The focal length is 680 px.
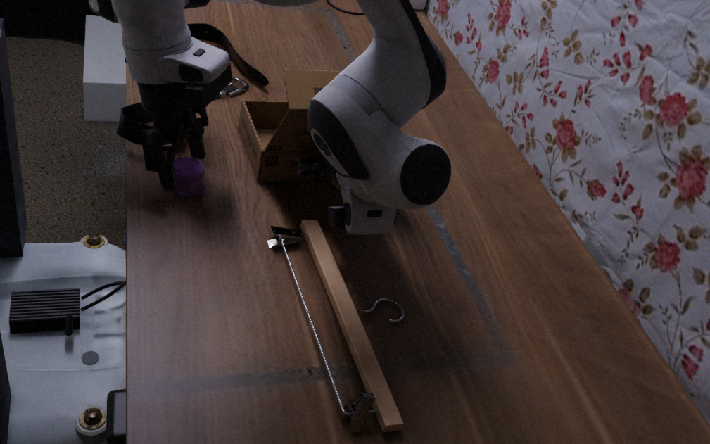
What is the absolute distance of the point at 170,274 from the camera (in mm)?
881

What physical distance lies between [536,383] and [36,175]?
1.890 m

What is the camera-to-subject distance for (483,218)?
1124 mm

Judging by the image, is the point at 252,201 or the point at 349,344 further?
the point at 252,201

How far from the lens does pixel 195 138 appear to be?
102.2 cm

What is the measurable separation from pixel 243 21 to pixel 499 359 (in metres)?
0.955

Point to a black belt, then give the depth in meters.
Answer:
(195, 28), 1.354 meters

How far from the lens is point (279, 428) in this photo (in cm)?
74.6

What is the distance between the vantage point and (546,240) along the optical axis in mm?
1118

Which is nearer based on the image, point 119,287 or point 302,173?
point 302,173

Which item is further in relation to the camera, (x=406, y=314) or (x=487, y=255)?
(x=487, y=255)

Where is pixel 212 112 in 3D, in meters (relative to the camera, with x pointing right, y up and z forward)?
(-0.250, 0.191, 1.183)

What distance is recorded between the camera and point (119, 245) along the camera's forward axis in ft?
6.782

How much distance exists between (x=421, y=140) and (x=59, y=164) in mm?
1873

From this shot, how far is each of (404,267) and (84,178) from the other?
5.306 feet

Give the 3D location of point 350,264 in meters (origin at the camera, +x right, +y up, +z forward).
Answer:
(-0.007, -0.061, 0.969)

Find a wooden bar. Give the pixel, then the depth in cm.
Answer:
[352,323], 86.1 cm

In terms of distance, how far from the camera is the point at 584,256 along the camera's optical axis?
110.7 centimetres

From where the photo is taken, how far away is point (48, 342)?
1369 millimetres
